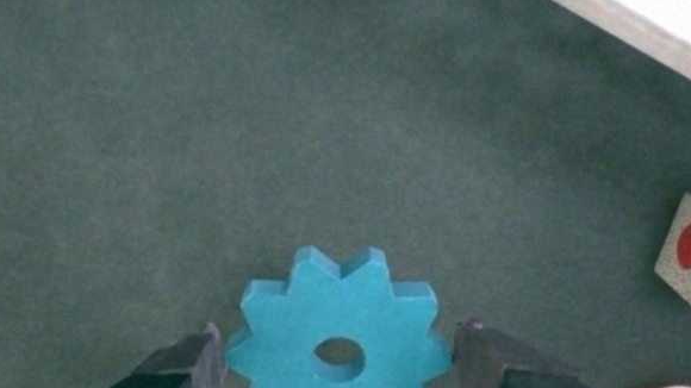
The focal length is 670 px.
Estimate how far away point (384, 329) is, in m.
0.154
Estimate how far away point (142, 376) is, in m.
0.129
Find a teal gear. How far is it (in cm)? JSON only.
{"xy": [305, 300], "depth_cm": 15.1}
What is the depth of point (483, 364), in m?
0.138
